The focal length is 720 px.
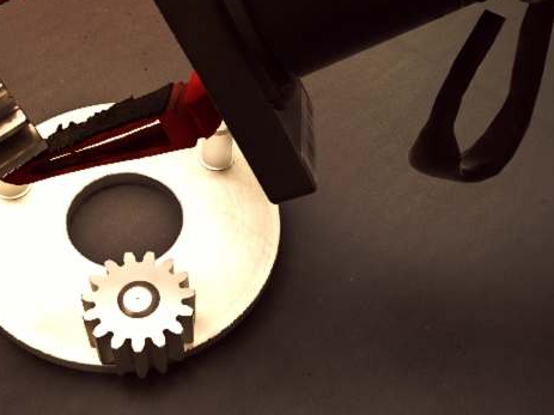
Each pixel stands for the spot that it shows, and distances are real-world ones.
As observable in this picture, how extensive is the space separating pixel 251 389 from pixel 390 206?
0.113 m

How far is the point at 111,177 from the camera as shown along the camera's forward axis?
334 millimetres

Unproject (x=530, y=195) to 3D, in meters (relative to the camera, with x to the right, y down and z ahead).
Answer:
(0.125, -0.006, 0.358)

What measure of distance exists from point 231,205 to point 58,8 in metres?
0.165

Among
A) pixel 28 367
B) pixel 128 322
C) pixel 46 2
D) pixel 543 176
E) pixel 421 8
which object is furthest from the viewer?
pixel 46 2

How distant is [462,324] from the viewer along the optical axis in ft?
1.030

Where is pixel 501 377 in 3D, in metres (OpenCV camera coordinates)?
(0.094, 0.071, 0.302)

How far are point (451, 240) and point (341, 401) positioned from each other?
9.7 cm

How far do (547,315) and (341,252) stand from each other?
9.5cm

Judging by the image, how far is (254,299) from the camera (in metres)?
0.302

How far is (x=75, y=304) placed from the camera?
0.962ft

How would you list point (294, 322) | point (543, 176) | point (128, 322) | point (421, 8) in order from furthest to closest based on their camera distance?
point (543, 176)
point (294, 322)
point (128, 322)
point (421, 8)

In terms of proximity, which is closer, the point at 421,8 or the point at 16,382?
the point at 421,8

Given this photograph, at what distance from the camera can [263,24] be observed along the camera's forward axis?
169mm

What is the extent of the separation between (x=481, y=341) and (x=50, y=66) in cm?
25.2

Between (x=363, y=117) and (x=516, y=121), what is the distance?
6.08 inches

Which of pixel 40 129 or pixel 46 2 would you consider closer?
pixel 40 129

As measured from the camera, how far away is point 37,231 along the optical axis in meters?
0.311

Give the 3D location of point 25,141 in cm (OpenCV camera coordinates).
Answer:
(-7.0, -1.8, 20.1)

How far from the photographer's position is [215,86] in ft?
0.591

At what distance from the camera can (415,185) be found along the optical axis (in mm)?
355

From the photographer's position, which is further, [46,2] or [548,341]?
[46,2]

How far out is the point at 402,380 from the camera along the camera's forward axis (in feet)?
0.973
